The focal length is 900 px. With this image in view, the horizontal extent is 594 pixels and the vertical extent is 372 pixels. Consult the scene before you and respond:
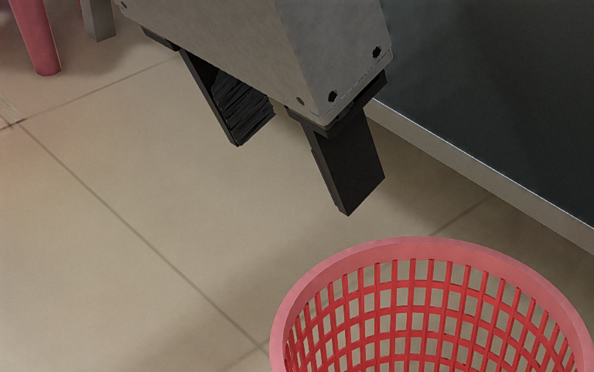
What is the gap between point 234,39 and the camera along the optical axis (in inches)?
13.99

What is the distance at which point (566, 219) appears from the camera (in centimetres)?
86.9

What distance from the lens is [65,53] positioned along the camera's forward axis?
5.075ft

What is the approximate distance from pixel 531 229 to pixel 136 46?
76.5 cm

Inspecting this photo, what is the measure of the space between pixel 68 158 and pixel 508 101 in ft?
2.113

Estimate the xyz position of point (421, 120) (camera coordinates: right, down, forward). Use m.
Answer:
(0.139, -0.072, 0.994)

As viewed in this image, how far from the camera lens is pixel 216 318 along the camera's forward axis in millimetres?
1053

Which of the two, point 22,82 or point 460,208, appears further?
point 22,82

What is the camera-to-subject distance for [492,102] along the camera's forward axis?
101.9 centimetres

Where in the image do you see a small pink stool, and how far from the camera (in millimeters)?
(38, 30), 1447 millimeters

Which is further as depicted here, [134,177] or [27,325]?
[134,177]

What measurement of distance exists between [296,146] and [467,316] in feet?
1.889

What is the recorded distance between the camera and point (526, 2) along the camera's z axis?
1207 millimetres

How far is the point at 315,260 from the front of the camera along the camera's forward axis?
112.6 cm

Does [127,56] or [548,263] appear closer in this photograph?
[548,263]

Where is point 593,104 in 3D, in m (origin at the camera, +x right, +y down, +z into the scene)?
(0.335, -0.092, 1.012)

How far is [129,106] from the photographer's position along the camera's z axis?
1411 millimetres

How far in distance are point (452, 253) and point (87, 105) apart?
82.1 cm

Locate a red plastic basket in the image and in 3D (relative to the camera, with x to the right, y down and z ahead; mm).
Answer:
(295, 300), at (-1, 91, 712)
